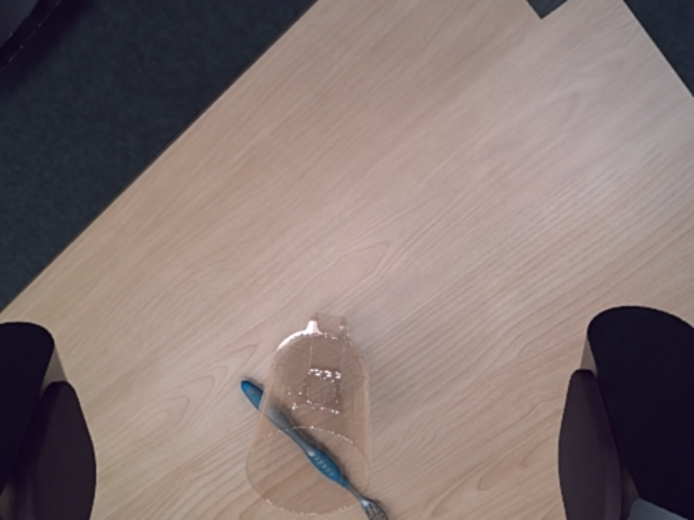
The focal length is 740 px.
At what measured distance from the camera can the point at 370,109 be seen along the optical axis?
0.43 meters

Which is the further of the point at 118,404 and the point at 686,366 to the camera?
the point at 118,404

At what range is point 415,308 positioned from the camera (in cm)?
50.7

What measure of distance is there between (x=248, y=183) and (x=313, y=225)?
4.9 centimetres

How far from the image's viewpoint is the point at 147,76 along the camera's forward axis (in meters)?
1.09

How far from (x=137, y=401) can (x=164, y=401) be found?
2.1 centimetres

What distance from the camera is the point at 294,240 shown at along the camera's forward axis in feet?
1.59

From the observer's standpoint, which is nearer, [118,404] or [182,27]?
[118,404]

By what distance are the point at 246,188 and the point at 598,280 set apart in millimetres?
237

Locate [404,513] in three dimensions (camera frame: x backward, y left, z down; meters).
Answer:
(-0.617, -0.048, 0.211)

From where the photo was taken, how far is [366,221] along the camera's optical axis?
18.65 inches

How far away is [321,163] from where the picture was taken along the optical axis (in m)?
0.45

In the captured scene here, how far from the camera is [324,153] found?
45.1cm

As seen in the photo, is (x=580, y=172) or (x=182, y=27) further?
(x=182, y=27)

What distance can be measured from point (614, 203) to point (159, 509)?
44.1 cm

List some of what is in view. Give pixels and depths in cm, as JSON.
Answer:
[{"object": "clear cup", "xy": [316, 387], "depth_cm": 46.3}]

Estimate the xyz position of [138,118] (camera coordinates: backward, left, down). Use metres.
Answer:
(-1.126, 0.315, -0.215)

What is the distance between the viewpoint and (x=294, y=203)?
469 millimetres
